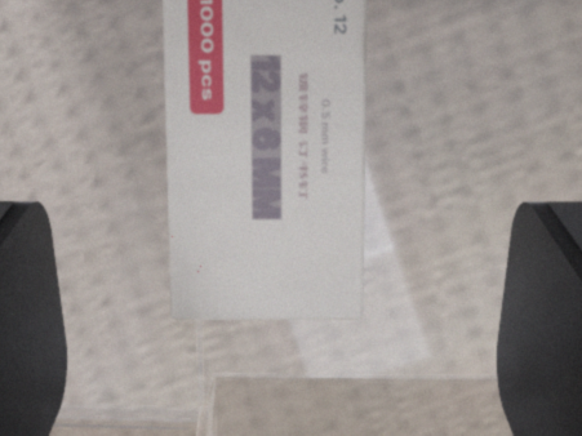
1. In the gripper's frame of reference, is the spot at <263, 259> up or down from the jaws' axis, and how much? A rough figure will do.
Down: 0.02m.
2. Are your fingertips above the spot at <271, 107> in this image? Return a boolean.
False.
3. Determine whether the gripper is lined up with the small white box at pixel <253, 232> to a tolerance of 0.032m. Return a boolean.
true
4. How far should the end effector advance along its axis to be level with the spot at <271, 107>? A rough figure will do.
About 0.05m.
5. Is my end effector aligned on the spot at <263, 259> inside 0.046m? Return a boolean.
true
